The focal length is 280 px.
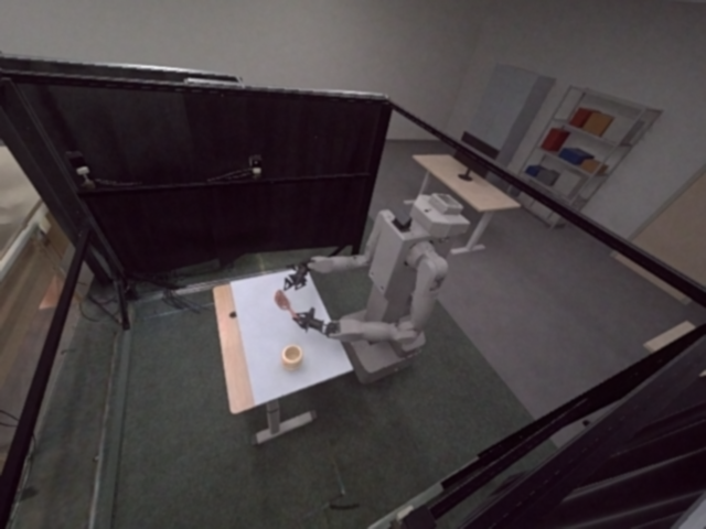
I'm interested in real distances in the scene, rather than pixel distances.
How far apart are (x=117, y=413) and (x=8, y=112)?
5.424ft

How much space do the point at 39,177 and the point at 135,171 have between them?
1.497ft

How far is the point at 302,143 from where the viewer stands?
7.019 feet

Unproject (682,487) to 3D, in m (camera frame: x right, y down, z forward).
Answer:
(0.663, 0.450, 0.560)

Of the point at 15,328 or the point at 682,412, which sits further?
the point at 15,328

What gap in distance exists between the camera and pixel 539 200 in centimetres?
120.1

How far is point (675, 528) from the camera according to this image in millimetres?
387

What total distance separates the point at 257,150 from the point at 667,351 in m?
2.361

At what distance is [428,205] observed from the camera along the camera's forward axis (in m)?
1.430

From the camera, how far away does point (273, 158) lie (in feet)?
7.065

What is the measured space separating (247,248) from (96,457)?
170.8 cm

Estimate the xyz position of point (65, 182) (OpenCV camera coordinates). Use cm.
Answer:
(-157.3, -45.0, 152.1)

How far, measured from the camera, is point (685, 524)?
389mm

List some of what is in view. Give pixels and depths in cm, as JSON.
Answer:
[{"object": "cream ringed cup", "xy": [292, 353], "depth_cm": 145.8}]

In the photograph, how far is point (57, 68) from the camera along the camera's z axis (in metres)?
1.497

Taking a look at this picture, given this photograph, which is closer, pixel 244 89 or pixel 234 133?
pixel 244 89

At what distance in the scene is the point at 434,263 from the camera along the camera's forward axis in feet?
4.328

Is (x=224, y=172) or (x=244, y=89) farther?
(x=224, y=172)
